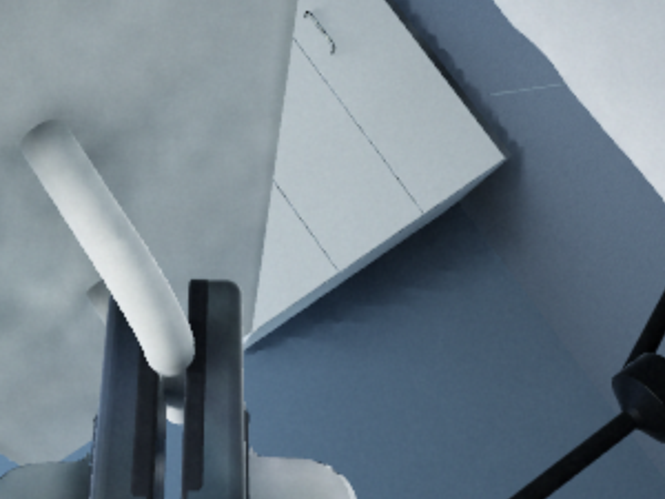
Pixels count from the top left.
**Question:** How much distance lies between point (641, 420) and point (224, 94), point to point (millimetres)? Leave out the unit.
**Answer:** 915

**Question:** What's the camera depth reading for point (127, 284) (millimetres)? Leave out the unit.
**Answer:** 110

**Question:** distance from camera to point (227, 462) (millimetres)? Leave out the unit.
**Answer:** 114

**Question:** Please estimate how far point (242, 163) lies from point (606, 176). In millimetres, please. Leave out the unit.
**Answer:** 1967

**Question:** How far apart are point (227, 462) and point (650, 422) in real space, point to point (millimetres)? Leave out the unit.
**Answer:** 931

